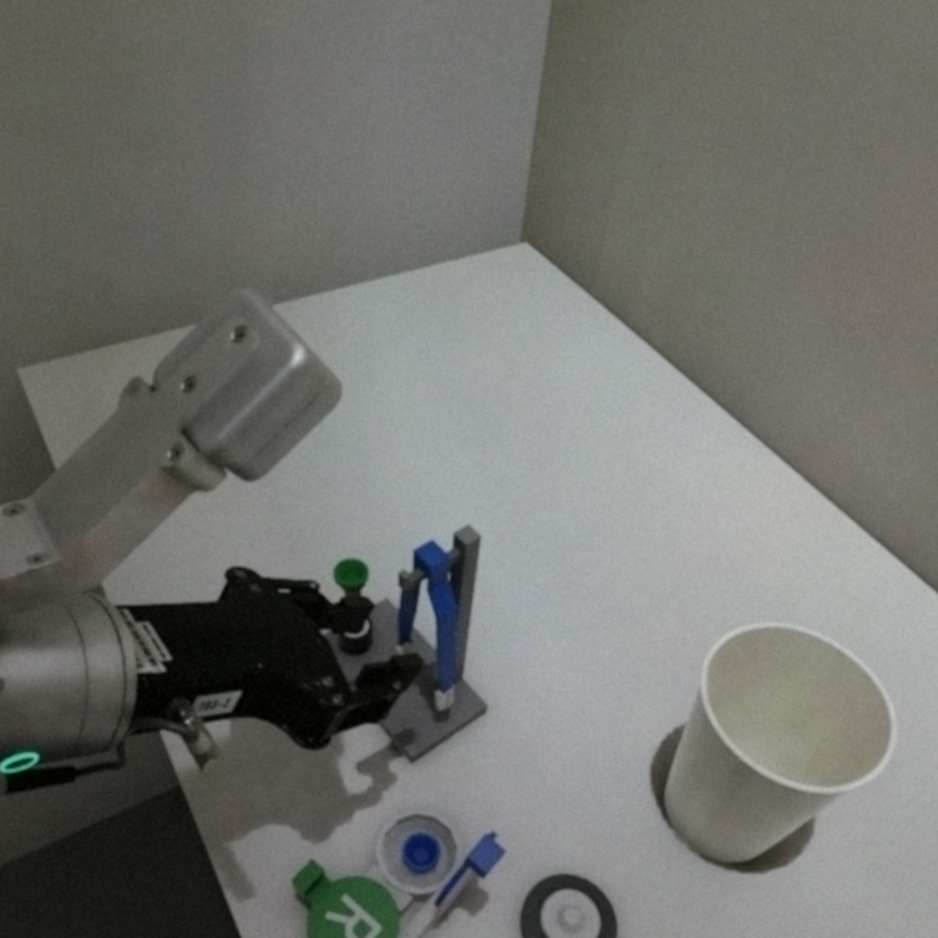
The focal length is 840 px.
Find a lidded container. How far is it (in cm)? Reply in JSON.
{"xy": [353, 921], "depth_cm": 39.9}
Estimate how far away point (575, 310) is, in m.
0.780
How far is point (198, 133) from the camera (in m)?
0.623
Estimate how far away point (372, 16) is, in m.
0.629
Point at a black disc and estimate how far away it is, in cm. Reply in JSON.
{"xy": [565, 909], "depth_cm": 41.1}
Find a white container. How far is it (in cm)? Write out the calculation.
Location: (794, 729)
Edges: (665, 795), (864, 663)
Size in pixels = √((864 - 665)² + (795 - 663)²) = 239 px
Real size ≈ 12.2 cm
Depth = focal length · real size / size in pixels = 840 · 12.2 / 239 = 42.9 cm
